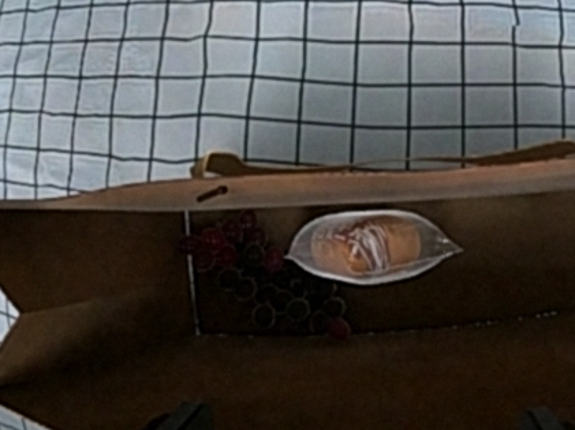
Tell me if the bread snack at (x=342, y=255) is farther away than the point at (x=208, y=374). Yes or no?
yes
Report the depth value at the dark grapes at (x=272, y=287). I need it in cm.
40.8 cm
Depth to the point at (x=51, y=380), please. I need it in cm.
24.3 cm
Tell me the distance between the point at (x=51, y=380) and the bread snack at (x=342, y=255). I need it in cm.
20.1 cm
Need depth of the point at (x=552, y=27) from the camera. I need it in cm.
37.1 cm
